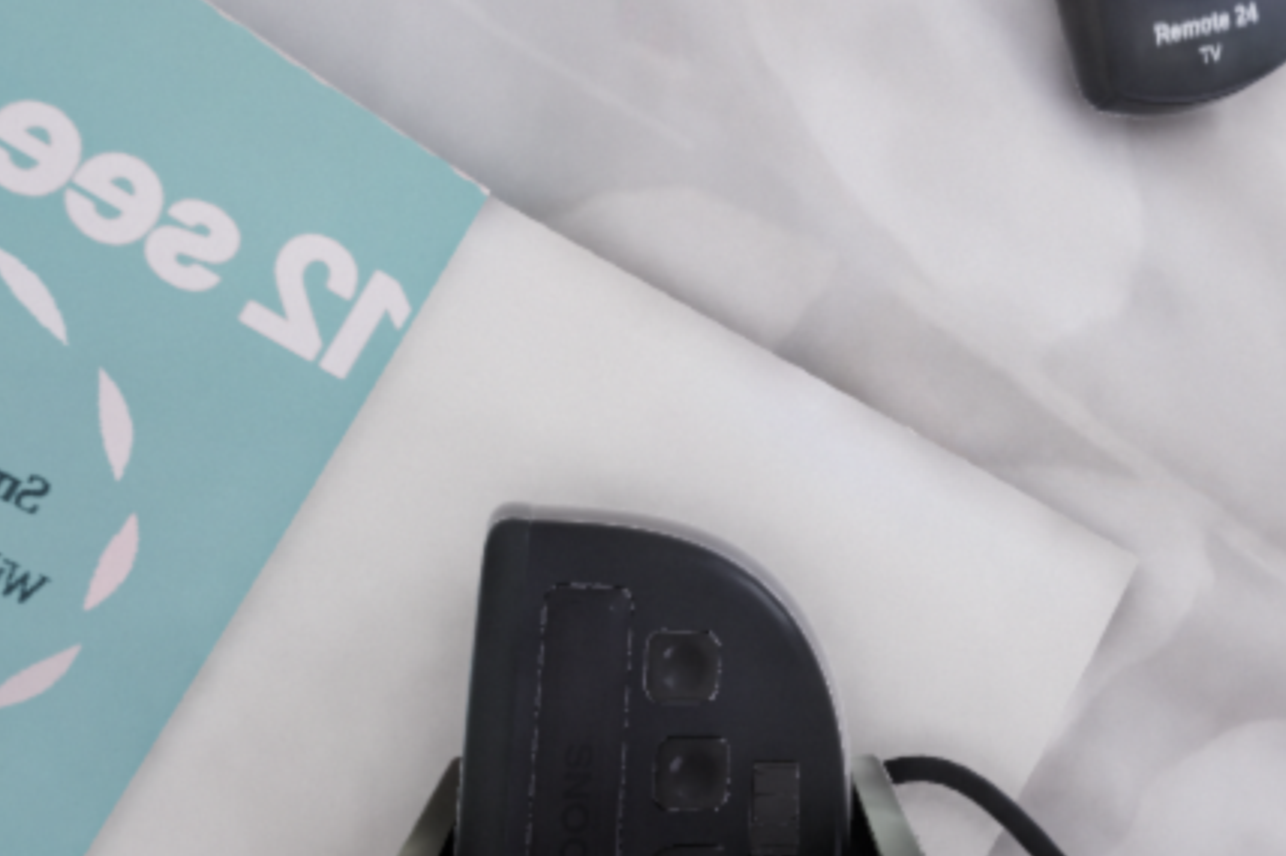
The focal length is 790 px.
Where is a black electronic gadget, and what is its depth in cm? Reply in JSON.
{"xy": [728, 767], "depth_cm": 11.8}
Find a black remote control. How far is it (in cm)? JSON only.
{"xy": [1182, 40], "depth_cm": 18.3}
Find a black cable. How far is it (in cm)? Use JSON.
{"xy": [972, 788], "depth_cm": 14.6}
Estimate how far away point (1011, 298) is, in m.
0.185
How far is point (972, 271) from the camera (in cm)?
18.5
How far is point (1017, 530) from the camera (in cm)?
17.3
